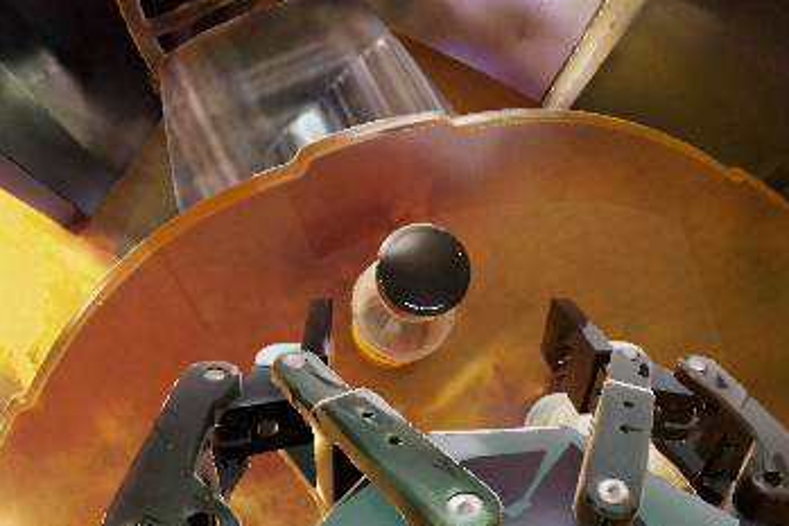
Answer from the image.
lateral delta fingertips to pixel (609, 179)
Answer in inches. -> Right: 8.0 in.
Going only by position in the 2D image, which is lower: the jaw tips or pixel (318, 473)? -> Pixel (318, 473).
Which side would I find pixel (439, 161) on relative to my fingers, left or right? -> Right.
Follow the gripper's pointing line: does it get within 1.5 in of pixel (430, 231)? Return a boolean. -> True
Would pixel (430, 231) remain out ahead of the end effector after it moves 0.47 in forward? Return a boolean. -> True
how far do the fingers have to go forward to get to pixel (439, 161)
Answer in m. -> 0.268 m.
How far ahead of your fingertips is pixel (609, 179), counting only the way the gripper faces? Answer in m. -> 0.263 m.
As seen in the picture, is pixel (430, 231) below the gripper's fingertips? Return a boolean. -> False.
